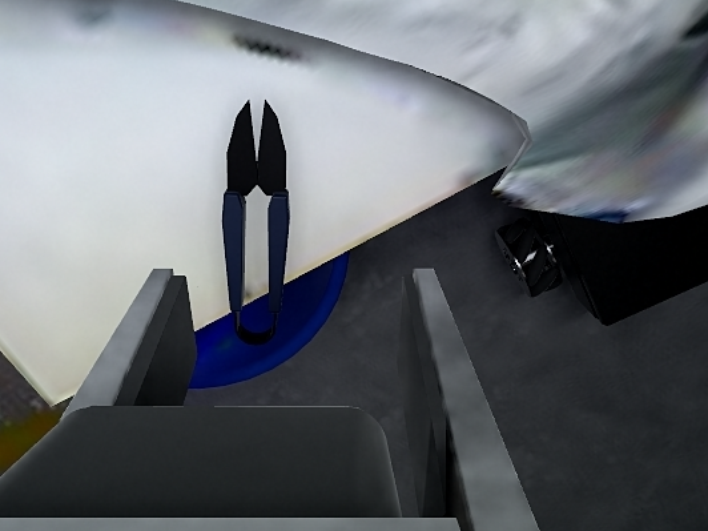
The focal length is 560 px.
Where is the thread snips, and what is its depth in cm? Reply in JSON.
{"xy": [270, 160], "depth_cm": 22.8}
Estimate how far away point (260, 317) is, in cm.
101.3
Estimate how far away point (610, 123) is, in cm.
20.4
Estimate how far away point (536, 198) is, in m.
0.23
